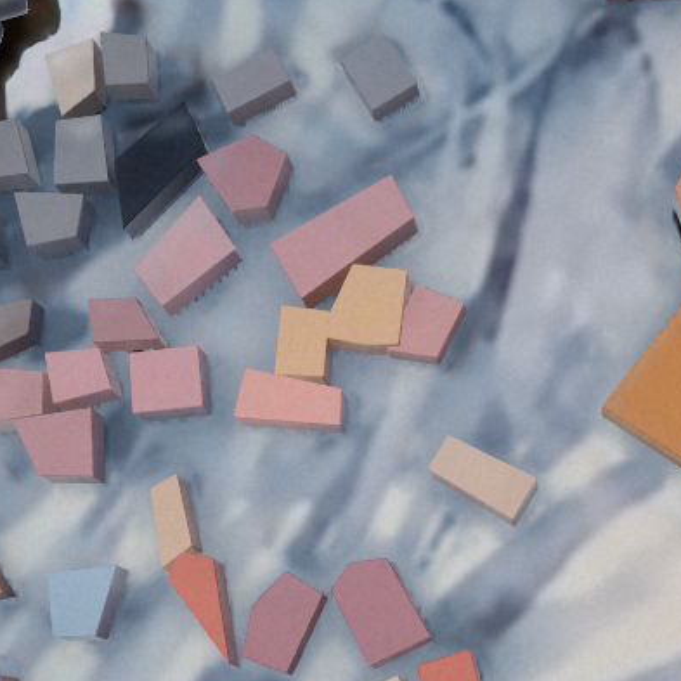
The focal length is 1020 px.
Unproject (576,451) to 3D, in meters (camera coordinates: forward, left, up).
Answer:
(0.166, -0.039, -0.018)

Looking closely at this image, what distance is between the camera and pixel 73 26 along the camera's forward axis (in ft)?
0.746

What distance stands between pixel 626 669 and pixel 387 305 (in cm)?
7.1

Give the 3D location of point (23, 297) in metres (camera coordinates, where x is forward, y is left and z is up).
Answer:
(0.203, 0.063, 0.008)

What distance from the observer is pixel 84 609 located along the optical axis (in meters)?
0.169

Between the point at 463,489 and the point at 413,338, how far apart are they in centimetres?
2.9

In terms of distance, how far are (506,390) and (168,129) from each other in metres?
0.086

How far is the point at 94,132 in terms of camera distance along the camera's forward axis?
207 millimetres

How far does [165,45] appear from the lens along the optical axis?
0.720 feet

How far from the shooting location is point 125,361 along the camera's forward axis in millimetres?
192

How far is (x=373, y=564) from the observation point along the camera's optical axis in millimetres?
161

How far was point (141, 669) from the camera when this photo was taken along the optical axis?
16.8cm

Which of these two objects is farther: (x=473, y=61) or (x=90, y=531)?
(x=473, y=61)

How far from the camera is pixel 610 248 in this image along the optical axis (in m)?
0.179

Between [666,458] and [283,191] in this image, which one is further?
[283,191]

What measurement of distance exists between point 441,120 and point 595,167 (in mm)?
31

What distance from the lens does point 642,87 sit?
190 millimetres

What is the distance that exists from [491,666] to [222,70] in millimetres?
130

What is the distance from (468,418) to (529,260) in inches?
1.22

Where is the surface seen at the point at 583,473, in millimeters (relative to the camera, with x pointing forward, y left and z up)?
(165, -40, -22)
